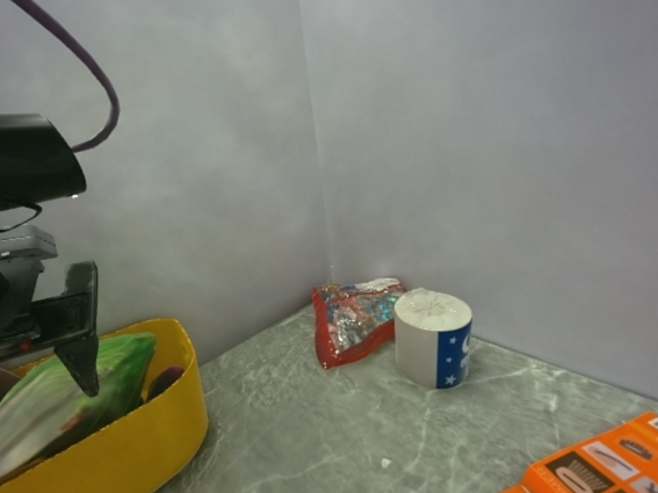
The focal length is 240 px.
So which is further, the surface at 241,108 or the surface at 590,117? Format: JSON
=> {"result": "surface at 241,108"}
does the toilet paper roll at pixel 421,316 exceed 16 centimeters in distance from the camera
Format: JSON
=> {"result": true}
How much greater is the camera distance to the surface at 199,6 than to the surface at 383,483 (cm)? Format: JSON
=> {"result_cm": 17.3}
Estimate how far from the lens the surface at 576,433 is. In cm, please. Format: JSON
=> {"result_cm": 26.2}
Which of the surface at 520,401 and the surface at 345,233 is at the greater distance from the camera? Format: JSON
=> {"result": "surface at 345,233"}
What's the spatial distance between the surface at 590,117 and the toilet paper roll at pixel 421,316 (cm)? Format: JSON
=> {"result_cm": 30.2}
